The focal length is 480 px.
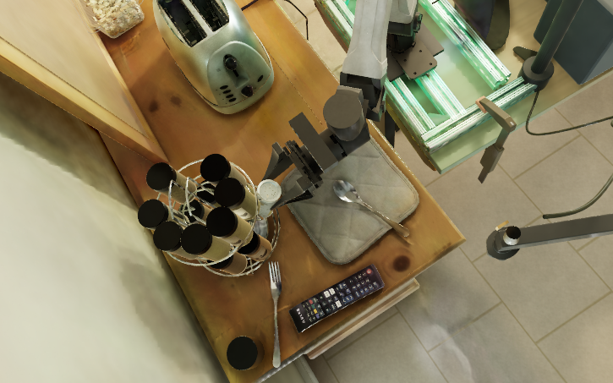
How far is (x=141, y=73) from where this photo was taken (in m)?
1.091

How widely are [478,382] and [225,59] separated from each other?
1.313 meters

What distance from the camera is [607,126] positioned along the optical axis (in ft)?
5.770

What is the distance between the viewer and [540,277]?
5.355 ft

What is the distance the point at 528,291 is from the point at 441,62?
0.929 m

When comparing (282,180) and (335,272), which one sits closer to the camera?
(335,272)

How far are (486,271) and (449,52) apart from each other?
86.9 centimetres

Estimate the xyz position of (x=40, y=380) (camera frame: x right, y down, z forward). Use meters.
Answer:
(-0.252, 0.178, 0.450)

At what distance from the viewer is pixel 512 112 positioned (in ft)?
3.427

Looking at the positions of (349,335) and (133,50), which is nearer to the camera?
(133,50)

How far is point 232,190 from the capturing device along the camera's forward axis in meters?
0.694

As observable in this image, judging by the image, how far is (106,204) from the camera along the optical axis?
87.5cm

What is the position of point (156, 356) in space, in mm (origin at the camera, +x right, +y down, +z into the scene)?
(-220, 243, 701)

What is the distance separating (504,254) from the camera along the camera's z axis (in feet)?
1.792

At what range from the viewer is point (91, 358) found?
546 millimetres

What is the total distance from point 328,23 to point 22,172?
870mm

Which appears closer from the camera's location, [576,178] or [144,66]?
[144,66]
